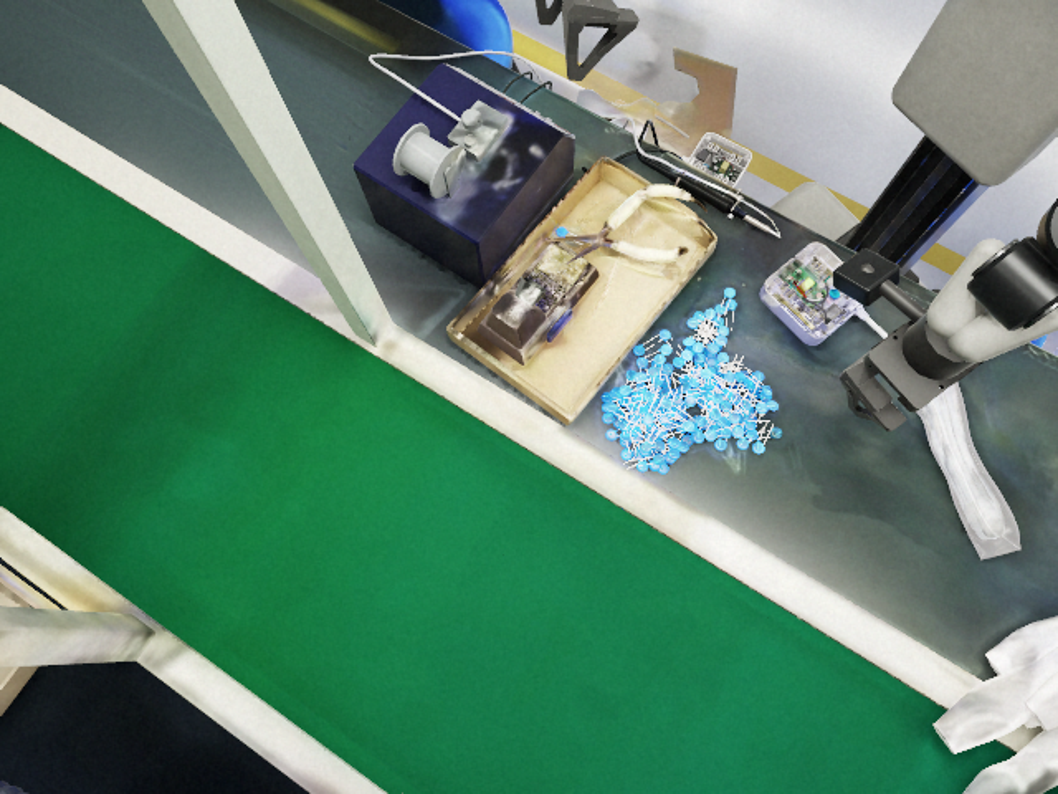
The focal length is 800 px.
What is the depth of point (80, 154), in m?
1.06
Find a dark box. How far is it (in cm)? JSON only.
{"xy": [433, 194], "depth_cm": 84.9}
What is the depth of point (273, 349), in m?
0.98
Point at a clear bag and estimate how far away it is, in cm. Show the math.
Position in the image: (944, 420)
Edges: (947, 482), (984, 467)
Size in pixels = sqrt((984 - 947)^2 + (482 - 467)^2) = 40 px
Physical size: about 4.2 cm
Depth = focal length * physical size / size in pixels = 800 * 4.2 / 40 = 84.0 cm
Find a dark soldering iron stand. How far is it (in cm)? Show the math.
Position in the image: (511, 320)
Edges: (499, 347), (570, 263)
Size in pixels = sqrt((570 - 499)^2 + (347 - 263)^2) = 110 px
Physical size: about 13.5 cm
Depth = focal length * physical size / size in pixels = 800 * 13.5 / 110 = 98.2 cm
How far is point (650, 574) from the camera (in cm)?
89.1
